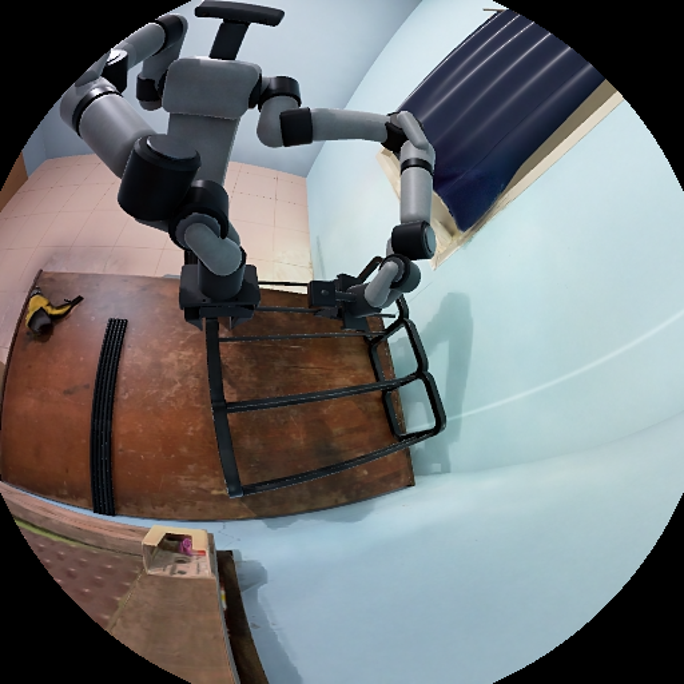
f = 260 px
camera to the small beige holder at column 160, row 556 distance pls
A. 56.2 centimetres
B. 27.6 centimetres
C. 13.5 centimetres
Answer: C.
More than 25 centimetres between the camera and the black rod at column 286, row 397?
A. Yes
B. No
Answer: A.
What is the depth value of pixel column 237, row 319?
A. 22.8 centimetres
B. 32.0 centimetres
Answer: B.
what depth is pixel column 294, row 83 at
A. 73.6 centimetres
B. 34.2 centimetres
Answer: B.
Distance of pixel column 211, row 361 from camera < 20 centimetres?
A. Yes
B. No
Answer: B.
